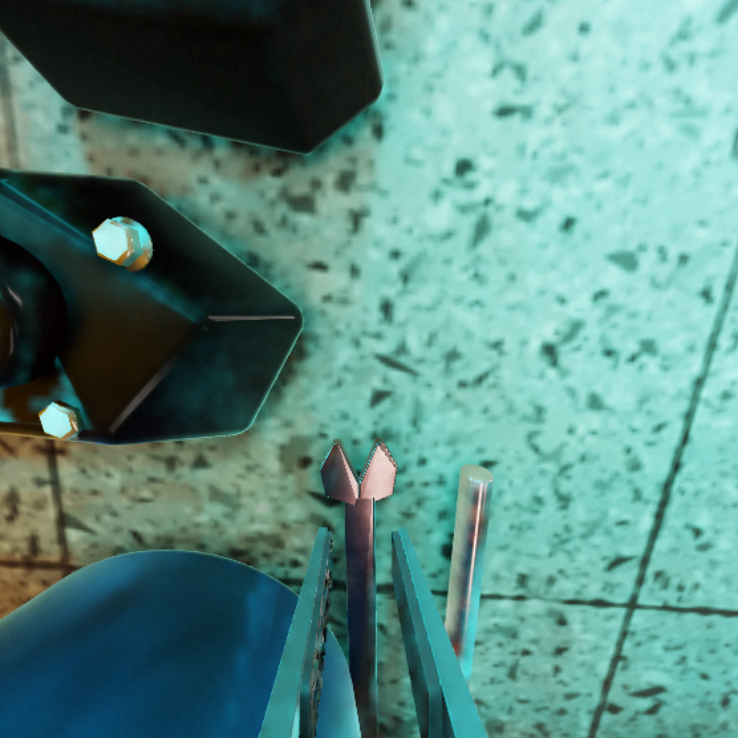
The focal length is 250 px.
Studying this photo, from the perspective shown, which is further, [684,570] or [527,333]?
[684,570]

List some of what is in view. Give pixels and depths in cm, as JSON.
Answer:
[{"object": "axle", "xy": [462, 619], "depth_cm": 13.5}, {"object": "big spanner", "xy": [332, 469], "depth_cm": 12.2}]

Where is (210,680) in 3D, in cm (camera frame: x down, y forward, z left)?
(9.8, 8.7, 5.2)

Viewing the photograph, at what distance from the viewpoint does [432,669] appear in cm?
6.6

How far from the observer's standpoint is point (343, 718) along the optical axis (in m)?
0.12

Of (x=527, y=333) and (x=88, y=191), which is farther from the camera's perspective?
(x=527, y=333)

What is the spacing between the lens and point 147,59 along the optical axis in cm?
6.1

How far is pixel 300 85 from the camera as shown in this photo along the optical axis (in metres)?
0.07

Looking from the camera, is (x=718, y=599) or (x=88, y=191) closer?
(x=88, y=191)

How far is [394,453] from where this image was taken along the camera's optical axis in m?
0.13

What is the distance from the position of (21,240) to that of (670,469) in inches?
10.11

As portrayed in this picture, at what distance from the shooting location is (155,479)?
12.5cm

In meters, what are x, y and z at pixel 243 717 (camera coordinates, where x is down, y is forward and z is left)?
(0.105, 0.085, 0.039)

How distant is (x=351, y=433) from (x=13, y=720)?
115 mm

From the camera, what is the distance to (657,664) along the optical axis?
0.17 meters

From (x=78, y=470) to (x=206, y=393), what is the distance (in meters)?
0.11

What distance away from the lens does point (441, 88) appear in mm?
92

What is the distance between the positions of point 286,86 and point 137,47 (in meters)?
0.04
